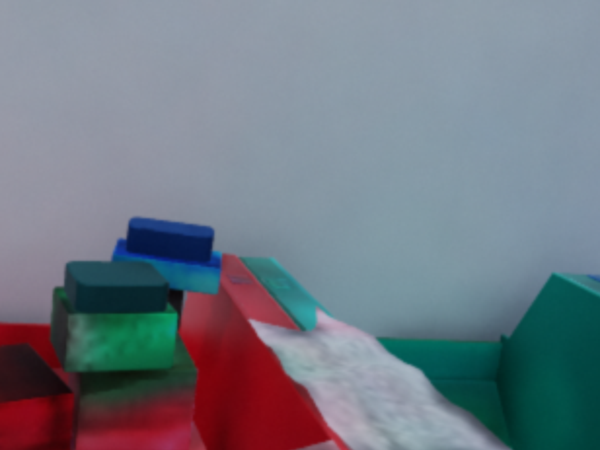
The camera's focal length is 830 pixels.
| camera depth of the blue toy brick @ x=199, y=267 | 8.3 inches. |
| lens-to-red toy brick @ x=2, y=382 distance | 7.4 inches. |
| point x=396, y=213 vs the green toy brick @ x=141, y=324 farther | Point x=396, y=213. |
| nearer of point x=279, y=300 and point x=513, y=71 | Point x=279, y=300. |
| point x=186, y=41 distance to camera | 10.7 inches. |
